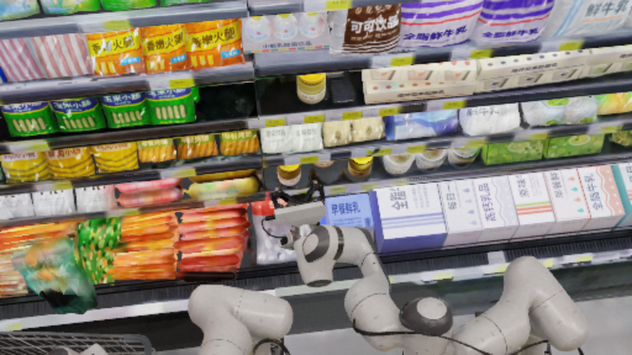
Range to the point at (149, 269)? (Unit: m) About 2.53 metres.
Checking: how far is the jar near (291, 176) from my camera right now? (Unit: m) About 2.36 metres.
Distance of the point at (182, 154) from the lens? (Unit: m) About 2.19 metres.
Let me know the depth of the point at (215, 245). (Unit: m) About 2.52 metres.
At what distance from the camera does the point at (128, 62) appear? (Unit: m) About 1.76 metres.
What is the distance between the camera and the point at (326, 245)? (Unit: m) About 2.12 metres.
